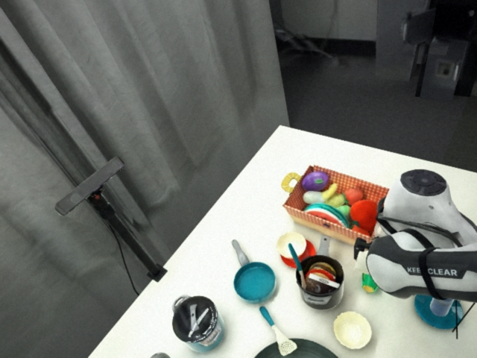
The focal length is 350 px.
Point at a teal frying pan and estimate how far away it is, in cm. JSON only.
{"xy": [256, 282], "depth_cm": 94.4}
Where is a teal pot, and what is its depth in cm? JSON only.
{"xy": [214, 340], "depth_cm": 78.2}
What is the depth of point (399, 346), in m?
0.77
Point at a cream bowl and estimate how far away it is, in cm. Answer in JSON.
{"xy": [355, 333], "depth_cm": 80.4}
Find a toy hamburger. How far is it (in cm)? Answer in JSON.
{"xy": [327, 274], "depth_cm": 84.0}
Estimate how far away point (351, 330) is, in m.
0.81
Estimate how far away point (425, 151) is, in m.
2.16
